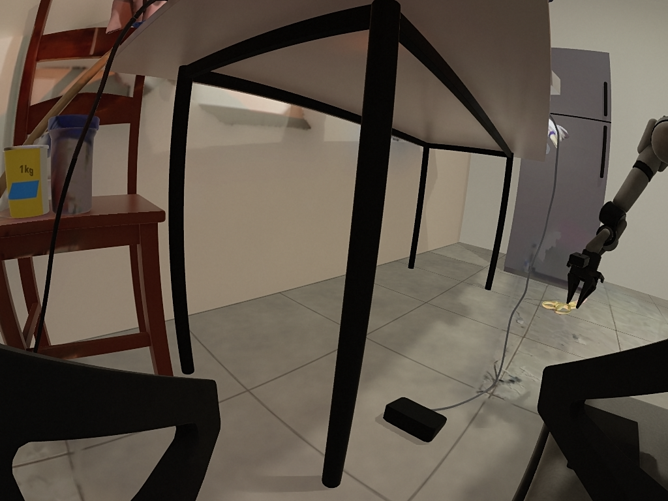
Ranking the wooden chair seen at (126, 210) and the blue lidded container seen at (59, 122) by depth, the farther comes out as the wooden chair.
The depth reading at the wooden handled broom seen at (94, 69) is 22.7 in.
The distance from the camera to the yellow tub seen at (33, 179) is 15.9 in.
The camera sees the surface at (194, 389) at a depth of 2.4 in.
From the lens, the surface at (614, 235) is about 22.7 in away.
